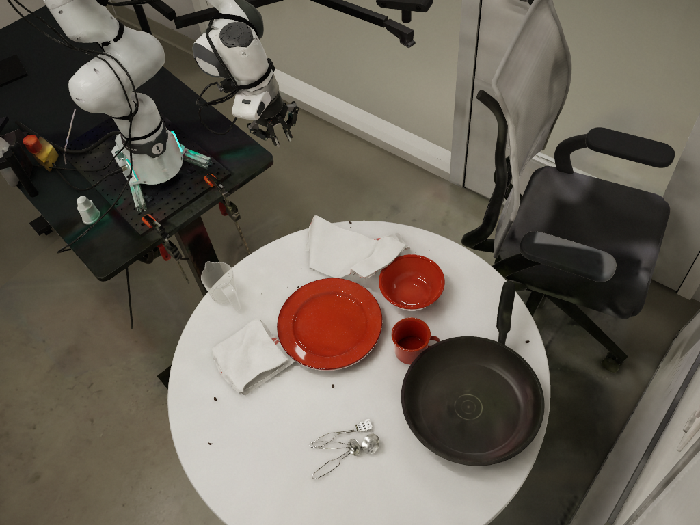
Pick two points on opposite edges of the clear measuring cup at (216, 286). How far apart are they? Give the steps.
Real span ≈ 7.3 cm
Edge pixels: (206, 289), (235, 283)
Apparent span = √((235 - 206)² + (289 - 283)²) = 30 px
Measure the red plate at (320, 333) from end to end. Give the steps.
Real span ≈ 26.2 cm
Edge pixels: (277, 324), (382, 324)
Apparent span = 382 - 277 = 105 px
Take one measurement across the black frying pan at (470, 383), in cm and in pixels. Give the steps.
Real span ≈ 30.0 cm
Edge pixels: (447, 339), (532, 440)
Apparent span = √((532 - 447)² + (440 - 339)²) = 132 px
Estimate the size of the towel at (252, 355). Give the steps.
Real span ≈ 16.0 cm
Edge pixels: (222, 376), (276, 339)
Apparent span = √((276 - 222)² + (376 - 339)²) = 65 px
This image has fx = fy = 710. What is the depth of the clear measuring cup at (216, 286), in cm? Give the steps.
Depth = focal length × real span / apparent span = 710 × 7.3 / 30 = 172.8 cm
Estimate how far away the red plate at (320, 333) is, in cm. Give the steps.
Depth = focal length × real span / apparent span = 710 × 26.2 / 105 = 177.2 cm
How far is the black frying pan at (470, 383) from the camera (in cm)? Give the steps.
Depth = focal length × real span / apparent span = 710 × 30.0 / 132 = 161.4 cm
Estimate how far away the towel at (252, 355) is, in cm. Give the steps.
Depth = focal length × real span / apparent span = 710 × 16.0 / 65 = 174.8 cm
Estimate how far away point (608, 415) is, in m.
2.382
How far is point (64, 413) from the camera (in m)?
2.520
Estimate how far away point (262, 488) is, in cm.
157.2
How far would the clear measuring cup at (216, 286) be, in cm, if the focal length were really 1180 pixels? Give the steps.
Depth = focal length × real span / apparent span = 1180 × 7.3 / 30 = 287.1 cm
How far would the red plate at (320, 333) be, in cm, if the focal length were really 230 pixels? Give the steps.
Depth = focal length × real span / apparent span = 230 × 26.2 / 105 = 57.4 cm
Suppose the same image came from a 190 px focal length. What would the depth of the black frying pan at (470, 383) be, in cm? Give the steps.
Depth = focal length × real span / apparent span = 190 × 30.0 / 132 = 43.2 cm
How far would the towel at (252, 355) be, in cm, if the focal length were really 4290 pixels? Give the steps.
Depth = focal length × real span / apparent span = 4290 × 16.0 / 65 = 1056.0 cm
